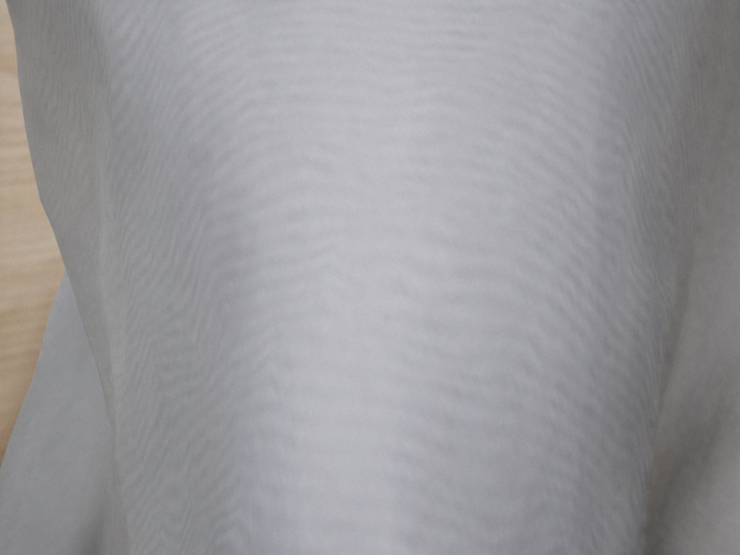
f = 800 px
measured depth of pixel (x=446, y=182) - 2.6 cm
estimated depth of pixel (x=519, y=159) - 2.8 cm
nearer the camera, pixel (x=75, y=303) or pixel (x=155, y=207) - pixel (x=155, y=207)
pixel (x=118, y=42) camera range - 3.6 cm
measured depth of pixel (x=345, y=127) - 2.8 cm
